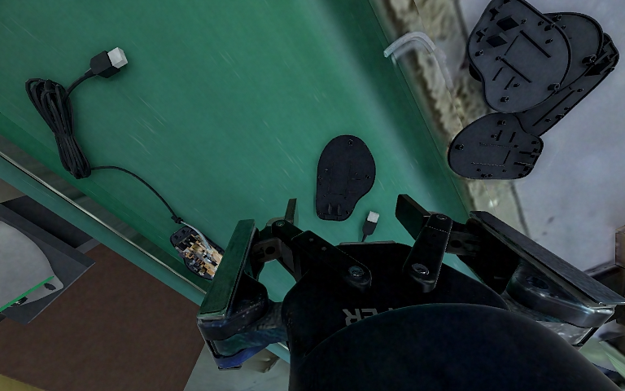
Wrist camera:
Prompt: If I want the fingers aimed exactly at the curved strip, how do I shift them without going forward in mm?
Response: right by 74mm, up by 127mm

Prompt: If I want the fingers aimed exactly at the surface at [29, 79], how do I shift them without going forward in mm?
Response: left by 301mm, up by 103mm

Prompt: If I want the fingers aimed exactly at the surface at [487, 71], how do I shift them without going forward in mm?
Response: right by 130mm, up by 109mm

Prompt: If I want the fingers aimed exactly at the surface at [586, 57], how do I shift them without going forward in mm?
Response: right by 227mm, up by 121mm

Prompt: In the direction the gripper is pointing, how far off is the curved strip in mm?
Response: 44mm

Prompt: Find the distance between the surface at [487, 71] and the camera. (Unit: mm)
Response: 169mm

